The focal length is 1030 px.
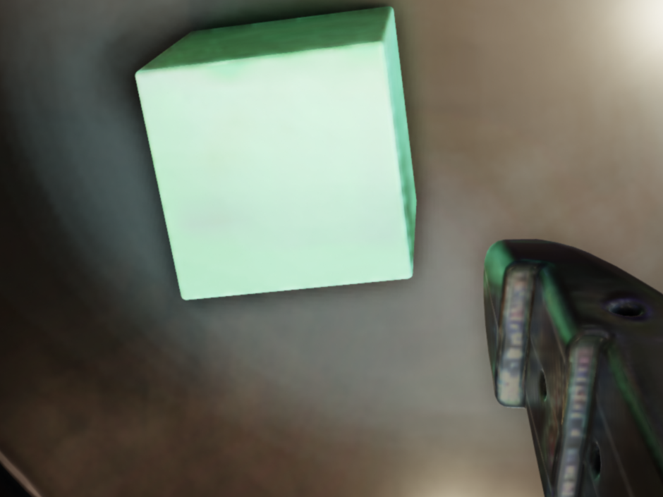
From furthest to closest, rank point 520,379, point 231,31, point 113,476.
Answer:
point 113,476 → point 231,31 → point 520,379

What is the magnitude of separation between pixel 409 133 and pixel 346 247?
2.1 cm

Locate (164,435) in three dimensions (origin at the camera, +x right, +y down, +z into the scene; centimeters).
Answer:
(-1.9, 2.1, 11.8)

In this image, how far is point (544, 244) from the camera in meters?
0.07

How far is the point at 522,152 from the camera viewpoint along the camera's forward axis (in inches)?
4.00

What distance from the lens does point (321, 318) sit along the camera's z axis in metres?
0.11

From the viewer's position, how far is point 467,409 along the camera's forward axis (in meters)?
0.11

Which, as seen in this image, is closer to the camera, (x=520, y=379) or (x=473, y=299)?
(x=520, y=379)

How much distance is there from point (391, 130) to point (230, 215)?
0.050 ft

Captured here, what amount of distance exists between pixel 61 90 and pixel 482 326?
50mm

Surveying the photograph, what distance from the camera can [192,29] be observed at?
0.10 m

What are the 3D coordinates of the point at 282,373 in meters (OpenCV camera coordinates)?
(-0.005, 0.014, 0.113)

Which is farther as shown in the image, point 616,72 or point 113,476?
point 113,476

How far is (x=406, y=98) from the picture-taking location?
10.1cm

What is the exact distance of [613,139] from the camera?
3.95 inches

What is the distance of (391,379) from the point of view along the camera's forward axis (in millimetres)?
112

